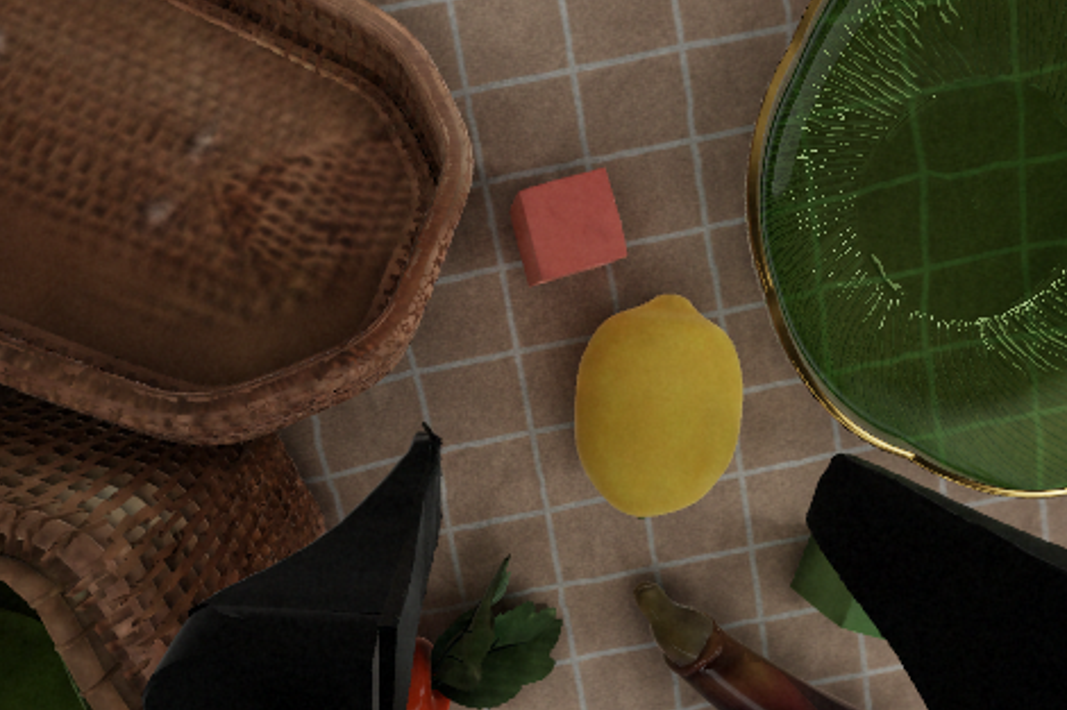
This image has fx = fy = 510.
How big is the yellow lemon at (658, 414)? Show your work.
Physical size ≈ 8.4 cm
Edge pixels: (658, 297), (658, 514)
Size in the image = 514 - 297 = 217 px
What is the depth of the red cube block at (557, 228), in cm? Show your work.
Physical size ≈ 4.2 cm
Edge pixels: (517, 240), (617, 212)
Size in the image = √((617 - 517)² + (240 - 212)²) = 104 px
Distance = focal length × physical size / size in the image = 510 × 4.2 / 104 = 20.6 cm
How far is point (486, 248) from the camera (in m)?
0.226
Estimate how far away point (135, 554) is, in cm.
12.6
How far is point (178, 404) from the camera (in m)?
0.134
